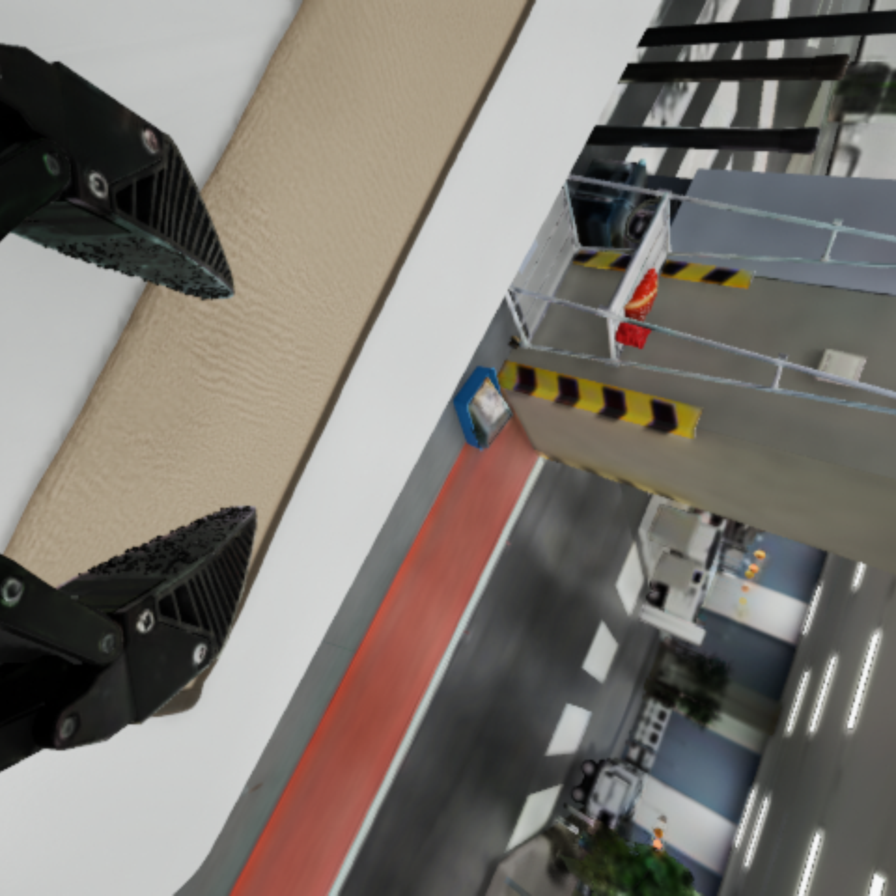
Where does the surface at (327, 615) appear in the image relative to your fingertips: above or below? below
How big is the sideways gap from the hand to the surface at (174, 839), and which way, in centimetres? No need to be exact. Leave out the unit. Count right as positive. -16
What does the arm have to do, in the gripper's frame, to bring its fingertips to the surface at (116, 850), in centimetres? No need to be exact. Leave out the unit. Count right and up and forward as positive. (-17, -31, 14)
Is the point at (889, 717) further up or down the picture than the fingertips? down
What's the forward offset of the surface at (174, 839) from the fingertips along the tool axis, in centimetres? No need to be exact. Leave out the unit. 18
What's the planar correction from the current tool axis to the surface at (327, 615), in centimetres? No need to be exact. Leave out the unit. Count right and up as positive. (-7, -19)
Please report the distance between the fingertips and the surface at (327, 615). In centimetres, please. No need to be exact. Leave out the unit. 35
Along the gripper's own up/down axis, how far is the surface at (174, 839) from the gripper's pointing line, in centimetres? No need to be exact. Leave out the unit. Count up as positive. -33
